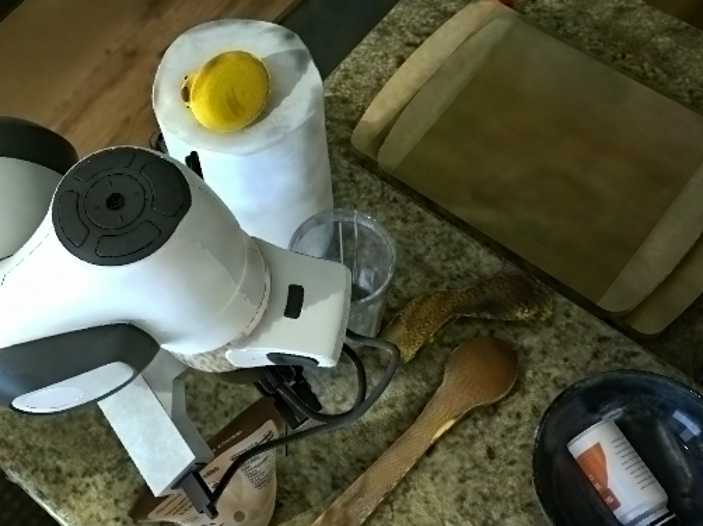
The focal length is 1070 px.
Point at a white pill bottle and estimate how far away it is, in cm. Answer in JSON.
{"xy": [609, 459], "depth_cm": 95.4}
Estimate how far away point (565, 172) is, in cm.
125.3
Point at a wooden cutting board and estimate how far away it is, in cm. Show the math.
Position in the image: (574, 133)
Edge pixels: (432, 74), (695, 241)
Apparent size = √((695 − 432)² + (241 − 74)²) = 312 px
True size ≈ 36.3 cm
Depth = focal length × true size ÷ apparent size = 1070 × 36.3 ÷ 312 = 124.5 cm
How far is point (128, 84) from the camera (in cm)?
248.1
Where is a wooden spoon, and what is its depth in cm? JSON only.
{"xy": [465, 378], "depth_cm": 105.6}
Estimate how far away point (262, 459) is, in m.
0.903
